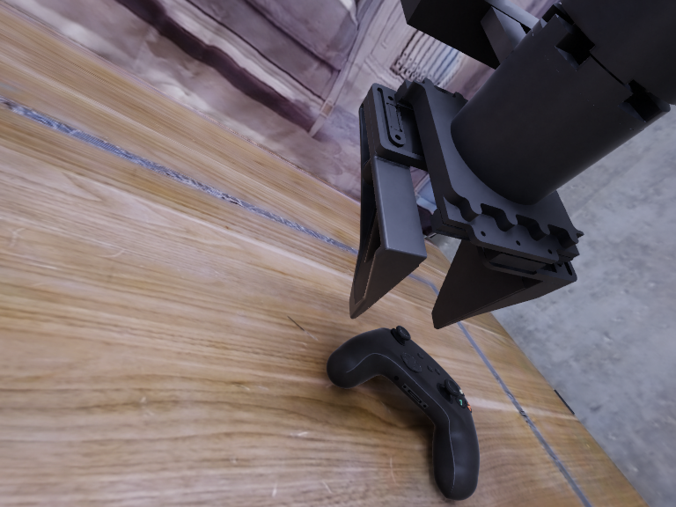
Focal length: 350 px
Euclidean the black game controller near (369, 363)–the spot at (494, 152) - 0.212 m.
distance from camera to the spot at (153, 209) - 0.336 m.
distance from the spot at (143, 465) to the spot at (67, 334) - 0.087 m.
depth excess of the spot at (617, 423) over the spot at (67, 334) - 0.400 m.
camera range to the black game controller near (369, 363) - 0.302 m.
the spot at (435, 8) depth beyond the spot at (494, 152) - 0.036 m.
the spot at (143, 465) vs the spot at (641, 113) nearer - The spot at (641, 113).
